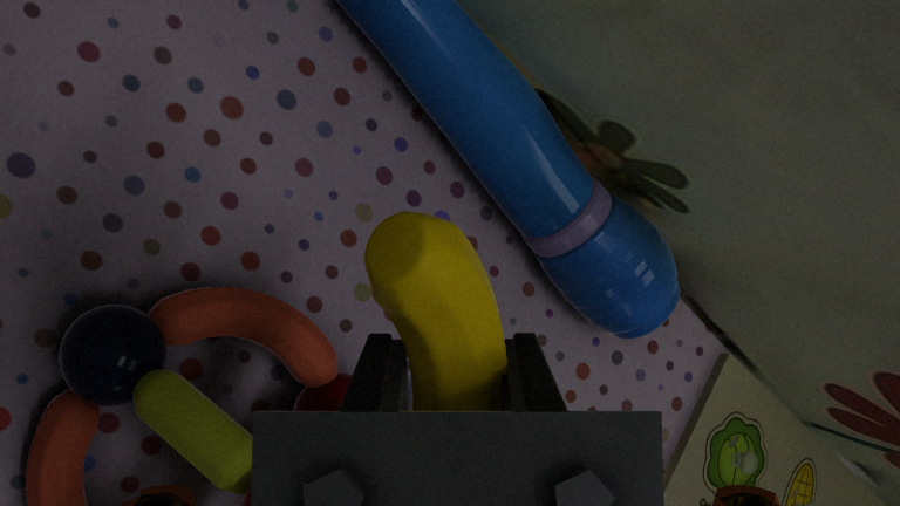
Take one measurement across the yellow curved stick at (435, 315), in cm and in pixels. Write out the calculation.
Real size ≈ 1.8 cm
Opposite edges: (396, 329), (494, 296)
Size in pixels = √((494 − 396)² + (329 − 296)²) = 103 px
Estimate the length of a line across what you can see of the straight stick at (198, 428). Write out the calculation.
Real size ≈ 1.8 cm
Opposite edges: (178, 452), (219, 407)
Size in pixels = √((219 − 178)² + (452 − 407)²) = 61 px
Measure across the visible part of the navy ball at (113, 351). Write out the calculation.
Real size ≈ 3.4 cm
Opposite edges: (75, 392), (147, 315)
Size in pixels = √((147 − 75)² + (392 − 315)²) = 105 px
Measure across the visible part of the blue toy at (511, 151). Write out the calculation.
Real size ≈ 4.0 cm
Opposite edges: (479, 180), (551, 117)
Size in pixels = √((551 − 479)² + (180 − 117)²) = 96 px
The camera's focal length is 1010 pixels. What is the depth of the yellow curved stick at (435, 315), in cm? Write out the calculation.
Depth = focal length × real size ÷ size in pixels = 1010 × 1.8 ÷ 103 = 17.7 cm
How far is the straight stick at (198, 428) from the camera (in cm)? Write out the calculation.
Depth = focal length × real size ÷ size in pixels = 1010 × 1.8 ÷ 61 = 29.8 cm
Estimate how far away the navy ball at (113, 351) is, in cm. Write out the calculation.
Depth = focal length × real size ÷ size in pixels = 1010 × 3.4 ÷ 105 = 32.7 cm
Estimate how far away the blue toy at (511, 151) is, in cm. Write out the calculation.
Depth = focal length × real size ÷ size in pixels = 1010 × 4.0 ÷ 96 = 42.1 cm
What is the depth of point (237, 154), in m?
0.38
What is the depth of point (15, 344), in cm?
34.3
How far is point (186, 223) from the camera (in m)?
0.38
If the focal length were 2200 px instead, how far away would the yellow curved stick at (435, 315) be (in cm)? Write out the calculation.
Depth = focal length × real size ÷ size in pixels = 2200 × 1.8 ÷ 103 = 38.4 cm
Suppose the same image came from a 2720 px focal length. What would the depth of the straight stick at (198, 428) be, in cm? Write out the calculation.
Depth = focal length × real size ÷ size in pixels = 2720 × 1.8 ÷ 61 = 80.3 cm
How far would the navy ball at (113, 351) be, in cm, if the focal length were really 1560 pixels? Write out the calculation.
Depth = focal length × real size ÷ size in pixels = 1560 × 3.4 ÷ 105 = 50.5 cm
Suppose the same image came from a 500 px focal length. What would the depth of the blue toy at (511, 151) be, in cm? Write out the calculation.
Depth = focal length × real size ÷ size in pixels = 500 × 4.0 ÷ 96 = 20.8 cm
